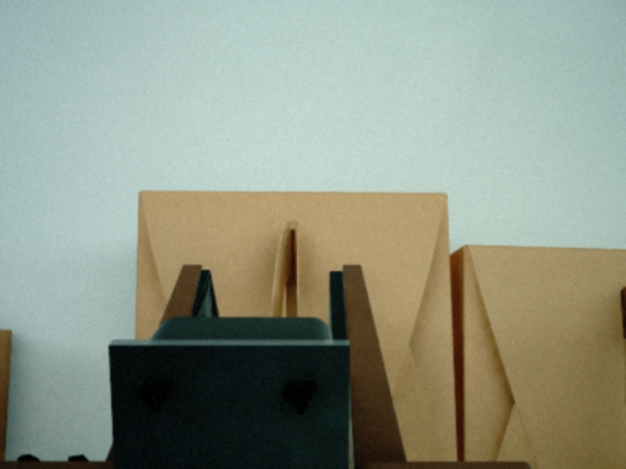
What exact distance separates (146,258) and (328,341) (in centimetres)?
14.9

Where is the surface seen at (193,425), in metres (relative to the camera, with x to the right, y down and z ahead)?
(-0.014, 0.022, 0.083)

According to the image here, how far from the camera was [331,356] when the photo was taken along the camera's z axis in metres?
0.081

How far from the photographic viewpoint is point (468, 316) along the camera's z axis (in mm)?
218

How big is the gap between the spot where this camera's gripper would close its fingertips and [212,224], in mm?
55

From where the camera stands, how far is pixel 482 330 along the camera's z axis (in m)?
0.218

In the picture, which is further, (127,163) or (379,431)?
(127,163)

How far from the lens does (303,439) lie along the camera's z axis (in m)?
0.083

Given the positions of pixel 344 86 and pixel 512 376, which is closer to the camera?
pixel 512 376

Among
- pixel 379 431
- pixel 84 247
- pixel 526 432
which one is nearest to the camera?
pixel 379 431

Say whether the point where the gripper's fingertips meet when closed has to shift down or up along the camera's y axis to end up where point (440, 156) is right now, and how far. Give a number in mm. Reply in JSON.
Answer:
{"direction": "up", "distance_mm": 52}

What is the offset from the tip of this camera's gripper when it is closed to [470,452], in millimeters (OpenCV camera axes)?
(55, 45, 39)

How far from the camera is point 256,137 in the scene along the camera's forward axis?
1.026ft

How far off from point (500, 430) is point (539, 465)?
0.047 ft

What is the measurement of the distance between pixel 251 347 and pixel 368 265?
0.445 ft

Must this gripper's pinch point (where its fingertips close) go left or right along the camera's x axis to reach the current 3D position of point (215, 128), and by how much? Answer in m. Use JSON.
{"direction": "left", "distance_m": 0.033}

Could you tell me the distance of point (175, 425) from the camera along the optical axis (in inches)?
3.26

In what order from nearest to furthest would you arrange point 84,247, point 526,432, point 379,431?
point 379,431 < point 526,432 < point 84,247

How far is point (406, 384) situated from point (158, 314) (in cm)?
7.7

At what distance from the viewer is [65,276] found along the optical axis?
0.304 meters

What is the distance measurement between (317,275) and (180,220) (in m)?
0.045

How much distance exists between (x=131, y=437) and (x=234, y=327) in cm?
1.9

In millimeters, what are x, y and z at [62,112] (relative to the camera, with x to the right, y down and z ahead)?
(-109, -53, 315)

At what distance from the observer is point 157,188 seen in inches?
12.19

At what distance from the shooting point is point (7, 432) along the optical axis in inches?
11.60

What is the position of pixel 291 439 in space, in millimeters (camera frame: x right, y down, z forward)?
(-2, 23, 83)

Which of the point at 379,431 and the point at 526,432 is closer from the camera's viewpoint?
the point at 379,431
